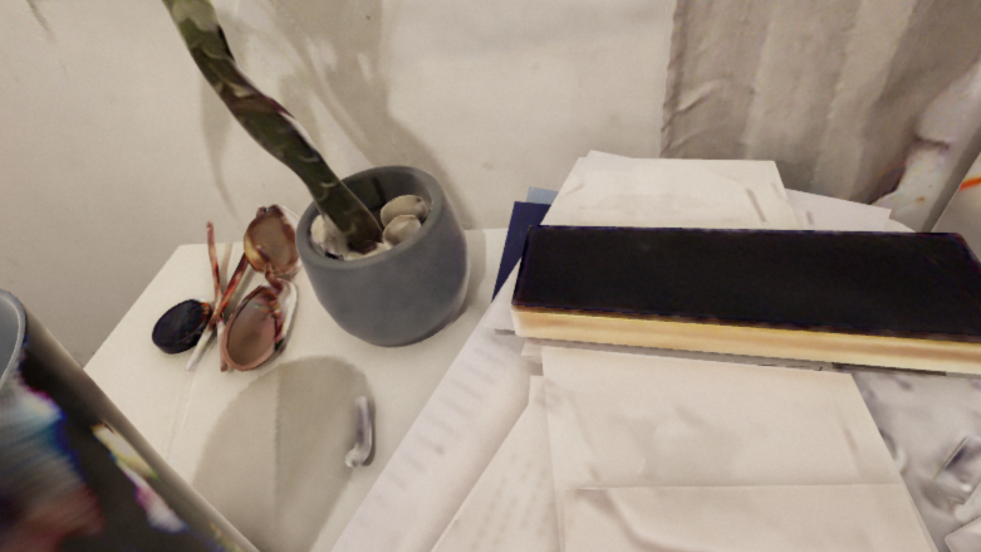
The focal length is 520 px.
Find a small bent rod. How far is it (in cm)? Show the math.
Pixel: (362, 416)
Edges: (355, 467), (367, 397)
Apparent size = √((367 − 355)² + (467 − 397)²) = 71 px
Actual size ≈ 3.2 cm
Distance from the camera = focal length × actual size ÷ apparent size = 520 × 3.2 ÷ 71 = 23.4 cm
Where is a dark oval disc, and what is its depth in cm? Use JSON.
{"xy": [185, 327], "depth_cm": 29.0}
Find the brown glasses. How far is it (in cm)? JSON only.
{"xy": [241, 338], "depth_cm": 26.7}
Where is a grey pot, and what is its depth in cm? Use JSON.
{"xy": [395, 278], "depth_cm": 22.5}
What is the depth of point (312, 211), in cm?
25.6
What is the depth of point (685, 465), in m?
0.139
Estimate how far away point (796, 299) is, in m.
0.154
